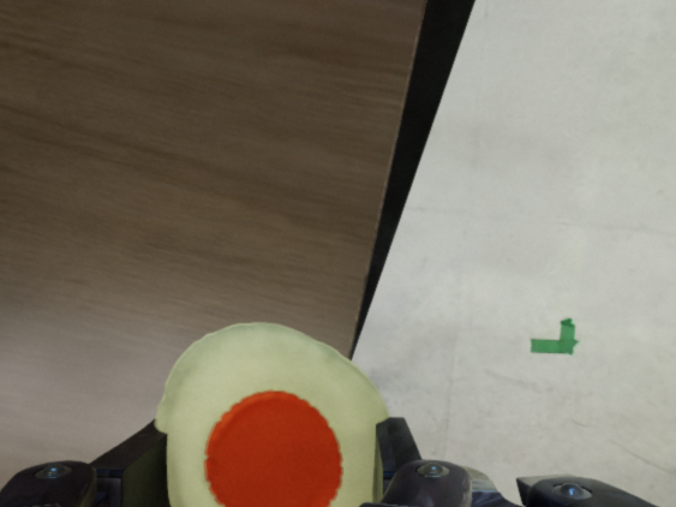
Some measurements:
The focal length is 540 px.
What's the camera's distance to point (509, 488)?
893 millimetres.
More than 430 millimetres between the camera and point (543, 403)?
Yep.
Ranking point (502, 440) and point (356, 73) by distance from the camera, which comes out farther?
Point (502, 440).
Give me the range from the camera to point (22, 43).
196 millimetres.
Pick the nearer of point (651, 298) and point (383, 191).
Point (383, 191).
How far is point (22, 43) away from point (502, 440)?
888 millimetres.
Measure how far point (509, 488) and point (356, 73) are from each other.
882 millimetres.
